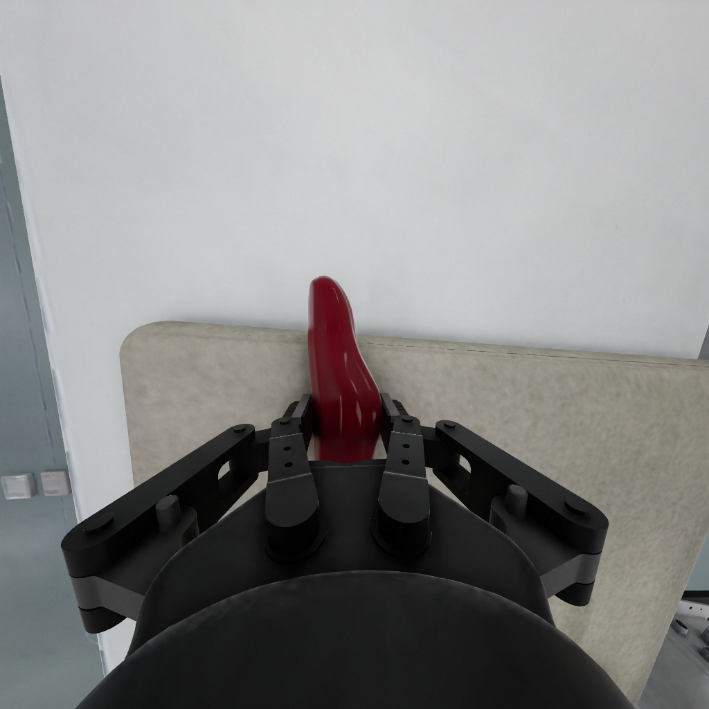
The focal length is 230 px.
<question>What depth does the camera see the surface at (11, 176) at (inches)?</question>
<answer>It's roughly 30 inches from the lens.</answer>
<question>What depth does the camera see the red pepper at (342, 361) at (inches)?</question>
<answer>It's roughly 5 inches from the lens.</answer>
<question>What depth does the camera see the surface at (22, 487) at (inches)?</question>
<answer>It's roughly 37 inches from the lens.</answer>
<question>What depth does the camera see the surface at (557, 422) at (inches)?</question>
<answer>It's roughly 7 inches from the lens.</answer>
<question>What depth does the camera see the surface at (10, 536) at (inches)?</question>
<answer>It's roughly 39 inches from the lens.</answer>
